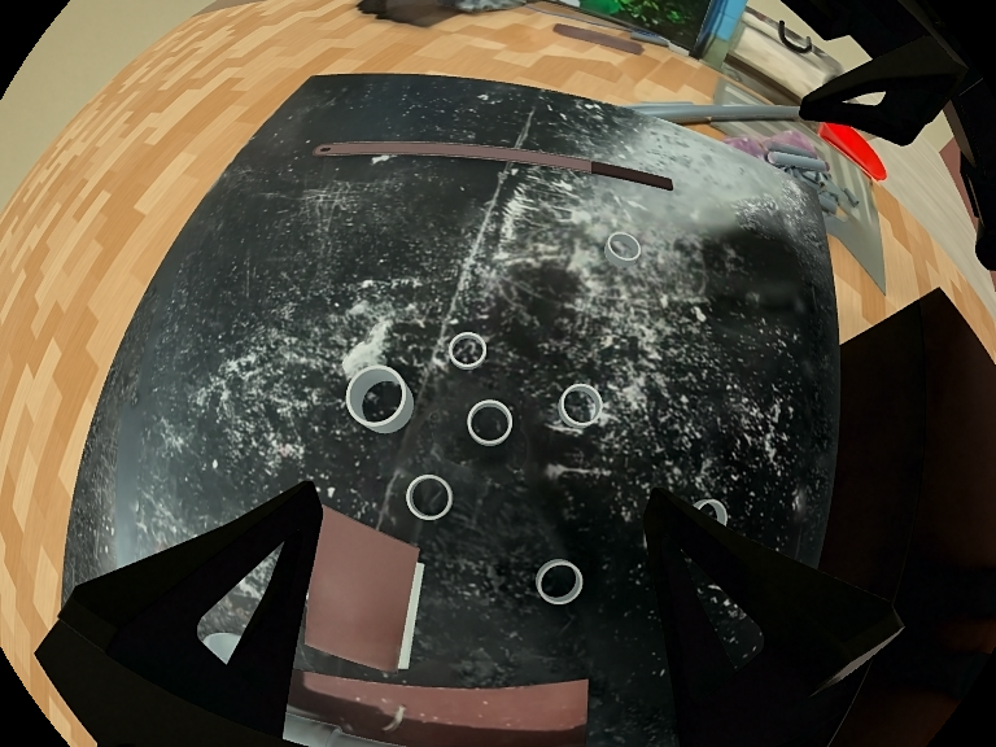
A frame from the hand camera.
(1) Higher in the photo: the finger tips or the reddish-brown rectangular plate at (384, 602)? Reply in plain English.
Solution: The finger tips are higher in the photo.
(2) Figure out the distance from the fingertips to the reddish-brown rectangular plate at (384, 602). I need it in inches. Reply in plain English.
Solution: Right now, the reddish-brown rectangular plate at (384, 602) is 3.7 in from the gripper tips.
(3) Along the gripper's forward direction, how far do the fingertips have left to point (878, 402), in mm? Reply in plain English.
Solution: Along the gripper's pointing direction, point (878, 402) lies ahead of the fingertips by 100 mm.
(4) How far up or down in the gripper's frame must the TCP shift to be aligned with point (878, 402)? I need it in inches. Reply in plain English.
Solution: The up/down offset of point (878, 402) from the tool axis, in the gripper's own frame, is 1.5 in down.
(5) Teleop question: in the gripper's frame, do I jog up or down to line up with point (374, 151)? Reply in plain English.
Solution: To aim directly at point (374, 151), the end effector must shift, in its own frame, up.
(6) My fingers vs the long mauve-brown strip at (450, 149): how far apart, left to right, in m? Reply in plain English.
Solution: I need to move sideways to line up with the long mauve-brown strip at (450, 149), and the move is 0.025 m to the left.
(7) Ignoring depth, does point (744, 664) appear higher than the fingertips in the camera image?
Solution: No.
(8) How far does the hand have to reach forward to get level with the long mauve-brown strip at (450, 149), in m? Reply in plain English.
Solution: The gripper's remaining advance to be level with the long mauve-brown strip at (450, 149) is 0.201 m.
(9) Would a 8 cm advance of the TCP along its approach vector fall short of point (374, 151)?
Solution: yes
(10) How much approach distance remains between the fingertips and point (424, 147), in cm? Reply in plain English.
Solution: Only counting the approach direction, point (424, 147) is forward of the fingertip plane by 20.3 cm.
